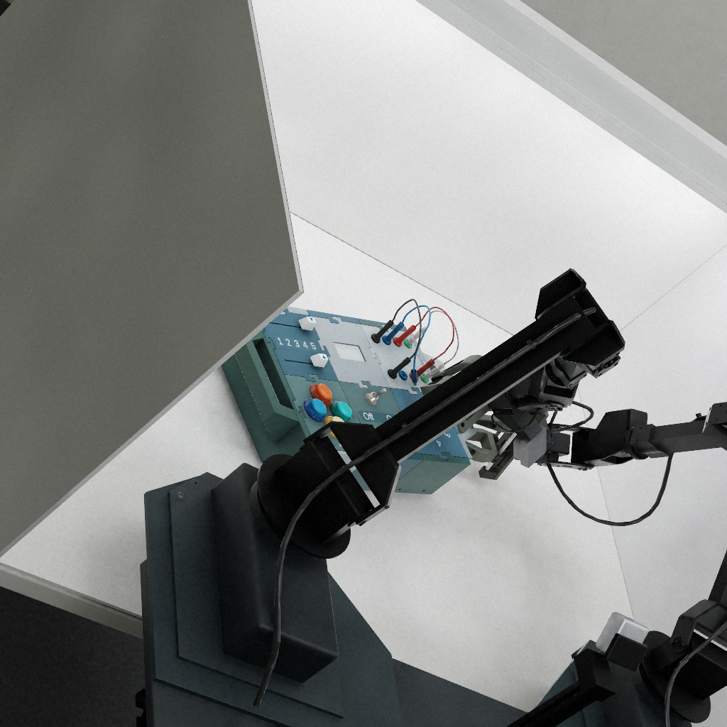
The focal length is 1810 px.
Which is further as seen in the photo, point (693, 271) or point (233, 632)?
point (693, 271)

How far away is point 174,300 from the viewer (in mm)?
1695

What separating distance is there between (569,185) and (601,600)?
1.947ft

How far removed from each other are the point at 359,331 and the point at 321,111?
0.32m

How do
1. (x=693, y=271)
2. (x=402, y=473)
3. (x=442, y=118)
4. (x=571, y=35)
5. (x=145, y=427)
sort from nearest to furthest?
(x=145, y=427), (x=402, y=473), (x=442, y=118), (x=693, y=271), (x=571, y=35)

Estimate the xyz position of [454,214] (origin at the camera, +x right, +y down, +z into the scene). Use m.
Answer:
(0.132, -0.215, 2.620)

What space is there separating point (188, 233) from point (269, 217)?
12.7cm

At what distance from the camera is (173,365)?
5.426 feet

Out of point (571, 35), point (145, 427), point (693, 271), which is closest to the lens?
point (145, 427)

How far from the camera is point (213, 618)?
1.78 m

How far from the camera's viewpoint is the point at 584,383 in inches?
113.14

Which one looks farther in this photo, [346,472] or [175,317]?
[346,472]

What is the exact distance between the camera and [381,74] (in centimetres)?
240.9

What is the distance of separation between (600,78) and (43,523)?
101.1 cm

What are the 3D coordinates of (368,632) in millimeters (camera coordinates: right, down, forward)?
(5, 290, 1948)

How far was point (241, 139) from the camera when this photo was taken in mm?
1711

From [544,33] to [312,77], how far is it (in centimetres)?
30.9

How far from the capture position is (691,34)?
388.6cm

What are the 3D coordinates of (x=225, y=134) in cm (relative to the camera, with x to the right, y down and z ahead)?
(-13.3, -22.0, 173.7)

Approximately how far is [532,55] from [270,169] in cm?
73.1

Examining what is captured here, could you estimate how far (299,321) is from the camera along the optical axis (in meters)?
2.25

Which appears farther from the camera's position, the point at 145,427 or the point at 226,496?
the point at 226,496

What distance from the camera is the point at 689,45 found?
3.91 meters
